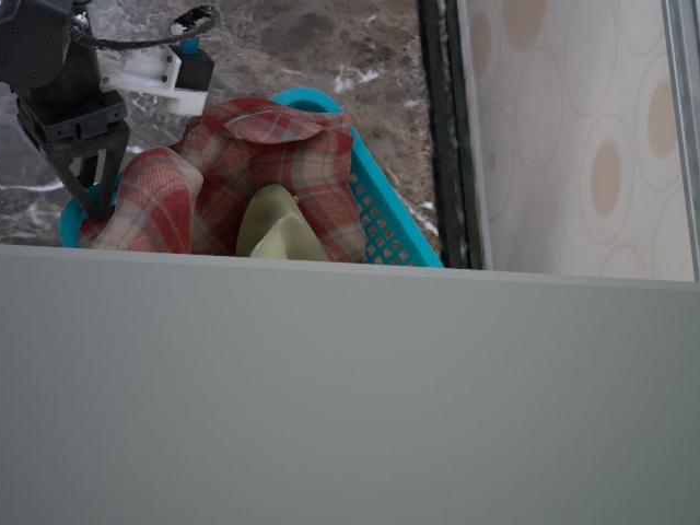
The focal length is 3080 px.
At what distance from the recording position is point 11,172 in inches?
97.19

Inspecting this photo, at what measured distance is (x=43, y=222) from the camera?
2.461 metres

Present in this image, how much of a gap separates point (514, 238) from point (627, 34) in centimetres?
26.8

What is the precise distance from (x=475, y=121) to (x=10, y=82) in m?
0.580

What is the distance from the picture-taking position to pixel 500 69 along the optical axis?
2.622 metres

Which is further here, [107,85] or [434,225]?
[434,225]

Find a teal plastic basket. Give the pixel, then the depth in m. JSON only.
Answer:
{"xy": [370, 170], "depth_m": 2.450}

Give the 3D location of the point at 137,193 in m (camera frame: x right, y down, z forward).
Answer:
(-0.159, -0.052, 2.308)

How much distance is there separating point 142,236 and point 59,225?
8.8 cm

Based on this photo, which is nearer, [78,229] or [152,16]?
[78,229]

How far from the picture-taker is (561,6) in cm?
249.7

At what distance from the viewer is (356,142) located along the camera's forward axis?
245.6 cm

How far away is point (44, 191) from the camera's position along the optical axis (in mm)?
2471

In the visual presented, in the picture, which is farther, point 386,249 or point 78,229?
point 386,249

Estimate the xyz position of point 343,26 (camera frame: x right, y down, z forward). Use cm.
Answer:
(-0.5, -20.0, 261.6)

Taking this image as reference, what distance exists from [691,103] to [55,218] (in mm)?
562

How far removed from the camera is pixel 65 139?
2.296 metres

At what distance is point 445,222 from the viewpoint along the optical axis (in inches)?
102.50
